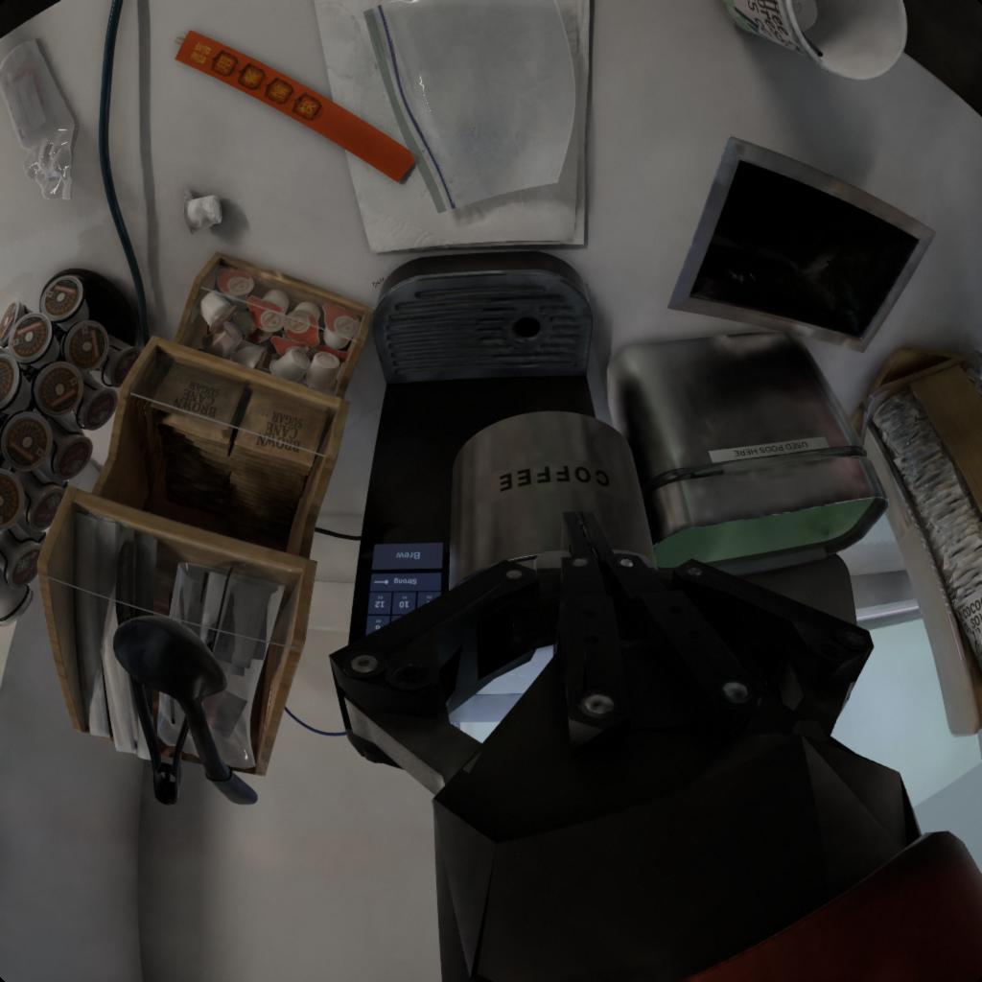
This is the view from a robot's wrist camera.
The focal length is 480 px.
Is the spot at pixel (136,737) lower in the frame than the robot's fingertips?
yes
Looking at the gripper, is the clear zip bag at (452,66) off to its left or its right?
left
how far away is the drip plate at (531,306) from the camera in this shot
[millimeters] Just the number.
385
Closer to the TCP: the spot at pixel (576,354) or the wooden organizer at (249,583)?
wooden organizer at (249,583)
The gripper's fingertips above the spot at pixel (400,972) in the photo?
yes
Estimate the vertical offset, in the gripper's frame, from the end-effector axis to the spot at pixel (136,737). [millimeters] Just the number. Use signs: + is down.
197
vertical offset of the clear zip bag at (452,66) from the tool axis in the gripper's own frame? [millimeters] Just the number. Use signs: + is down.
-267
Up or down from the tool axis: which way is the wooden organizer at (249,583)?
down
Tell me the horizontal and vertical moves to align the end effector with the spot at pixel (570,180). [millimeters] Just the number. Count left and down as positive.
-31, -198
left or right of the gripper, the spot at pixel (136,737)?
left
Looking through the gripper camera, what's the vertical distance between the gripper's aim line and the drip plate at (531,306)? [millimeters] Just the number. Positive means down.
-93
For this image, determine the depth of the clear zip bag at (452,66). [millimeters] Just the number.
232
